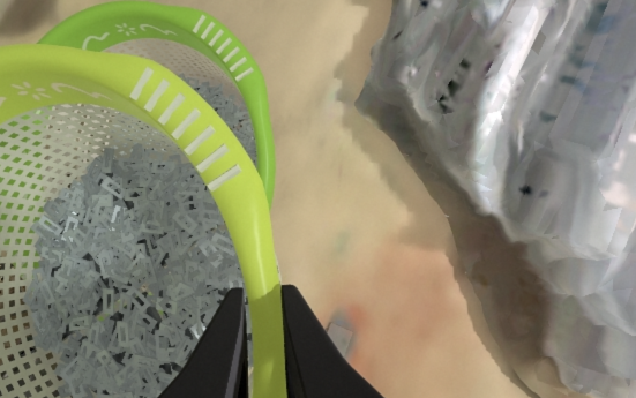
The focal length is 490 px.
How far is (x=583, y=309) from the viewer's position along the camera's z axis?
24.2 cm

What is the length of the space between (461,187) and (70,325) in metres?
0.18

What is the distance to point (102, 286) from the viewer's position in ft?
0.63

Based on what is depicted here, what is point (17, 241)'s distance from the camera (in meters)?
0.24

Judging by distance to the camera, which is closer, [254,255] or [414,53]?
[254,255]

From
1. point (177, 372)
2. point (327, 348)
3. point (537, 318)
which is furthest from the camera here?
point (537, 318)

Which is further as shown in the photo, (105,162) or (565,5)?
(565,5)

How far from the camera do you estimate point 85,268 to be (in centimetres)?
19.3

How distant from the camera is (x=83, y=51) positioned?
121 mm

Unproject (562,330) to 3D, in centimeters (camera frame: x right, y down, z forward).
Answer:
(11.3, 6.1, 24.4)

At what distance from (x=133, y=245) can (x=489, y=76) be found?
0.17 m

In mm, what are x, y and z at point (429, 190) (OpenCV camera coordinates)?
(57, -5, 261)

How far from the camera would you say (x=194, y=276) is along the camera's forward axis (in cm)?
17.9

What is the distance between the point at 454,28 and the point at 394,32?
38 mm

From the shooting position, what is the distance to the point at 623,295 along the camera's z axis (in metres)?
0.20

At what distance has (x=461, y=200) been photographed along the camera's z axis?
0.819 feet

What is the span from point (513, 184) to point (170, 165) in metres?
0.14

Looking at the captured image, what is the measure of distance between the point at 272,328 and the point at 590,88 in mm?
166

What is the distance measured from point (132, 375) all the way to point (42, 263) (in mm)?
64

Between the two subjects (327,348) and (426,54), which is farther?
(426,54)

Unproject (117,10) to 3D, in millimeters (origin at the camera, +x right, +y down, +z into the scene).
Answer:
(-96, -90, 223)

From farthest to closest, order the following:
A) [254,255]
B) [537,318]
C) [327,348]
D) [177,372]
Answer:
1. [537,318]
2. [177,372]
3. [254,255]
4. [327,348]

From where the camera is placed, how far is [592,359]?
0.23 meters
